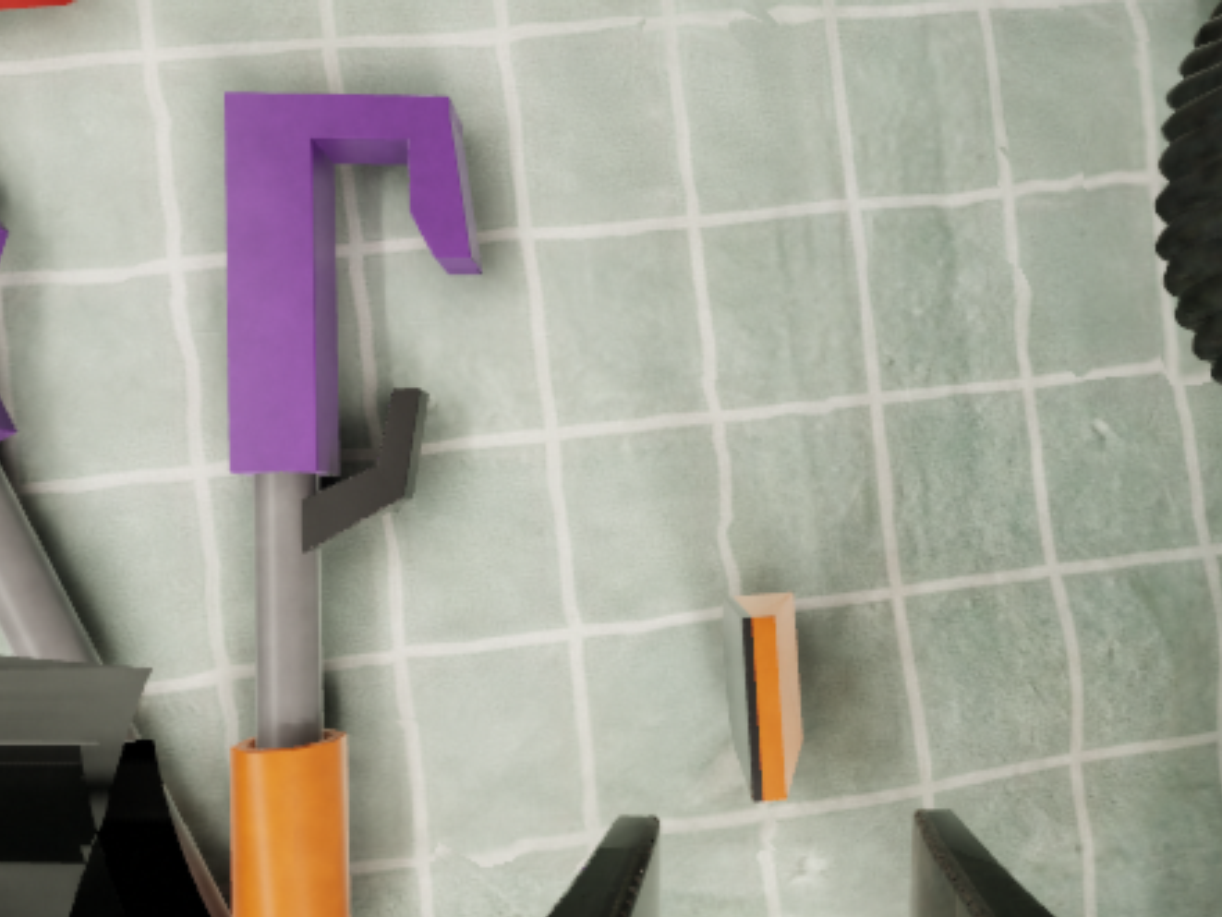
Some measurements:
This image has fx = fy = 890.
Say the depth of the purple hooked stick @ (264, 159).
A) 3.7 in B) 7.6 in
B
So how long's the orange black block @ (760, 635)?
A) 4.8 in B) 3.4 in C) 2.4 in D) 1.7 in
D
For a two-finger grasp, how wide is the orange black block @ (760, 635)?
0.7 in
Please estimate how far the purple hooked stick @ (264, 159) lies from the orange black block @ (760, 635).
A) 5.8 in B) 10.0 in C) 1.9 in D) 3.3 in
A
